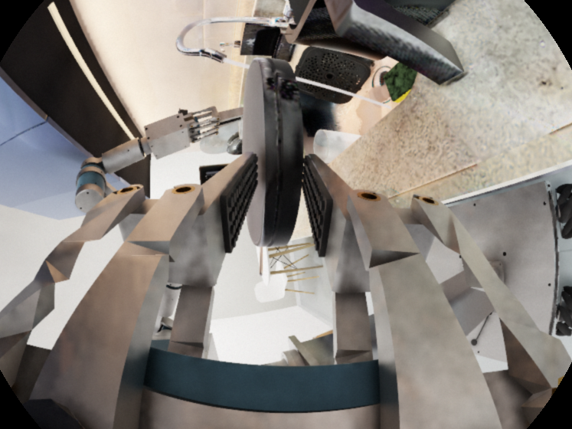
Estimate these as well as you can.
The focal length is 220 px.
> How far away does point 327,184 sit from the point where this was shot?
7.3 centimetres.
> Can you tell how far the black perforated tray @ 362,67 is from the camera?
44.2 centimetres.
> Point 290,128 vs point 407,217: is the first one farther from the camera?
Yes.
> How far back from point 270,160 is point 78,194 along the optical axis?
13.9 centimetres.
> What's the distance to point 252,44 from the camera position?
47.8 centimetres.
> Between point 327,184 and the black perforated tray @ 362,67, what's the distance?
53.9 centimetres.
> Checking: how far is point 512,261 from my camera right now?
41.6 centimetres.
